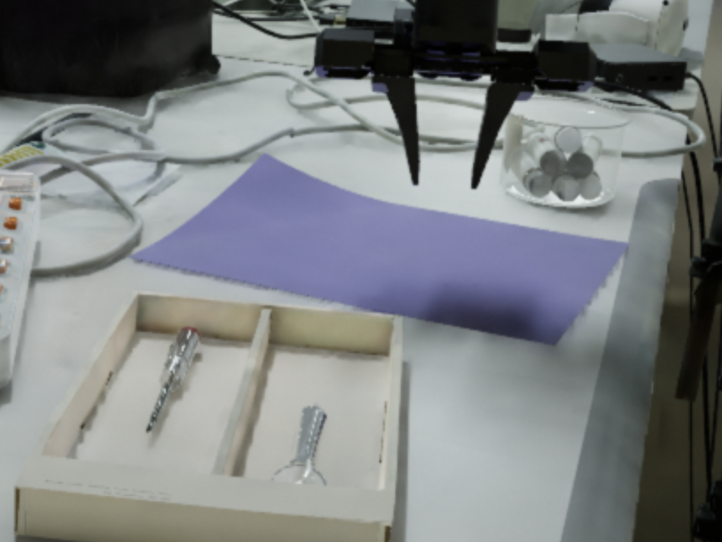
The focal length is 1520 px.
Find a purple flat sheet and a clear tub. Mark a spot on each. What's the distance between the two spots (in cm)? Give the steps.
Purple flat sheet: pixel (541, 290), depth: about 111.5 cm
Clear tub: pixel (526, 127), depth: about 132.4 cm
Gap in the image plane: about 13.5 cm
Depth gap = 132.4 - 111.5 = 20.9 cm
Total distance = sqrt(gap in the image plane^2 + depth gap^2) = sqrt(13.5^2 + 20.9^2) = 24.9 cm
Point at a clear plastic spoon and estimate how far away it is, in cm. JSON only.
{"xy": [309, 429], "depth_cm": 84.5}
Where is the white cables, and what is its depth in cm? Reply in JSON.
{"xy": [341, 103], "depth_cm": 152.9}
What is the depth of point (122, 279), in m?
1.087
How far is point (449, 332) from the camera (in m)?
1.026
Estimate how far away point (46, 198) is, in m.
1.266
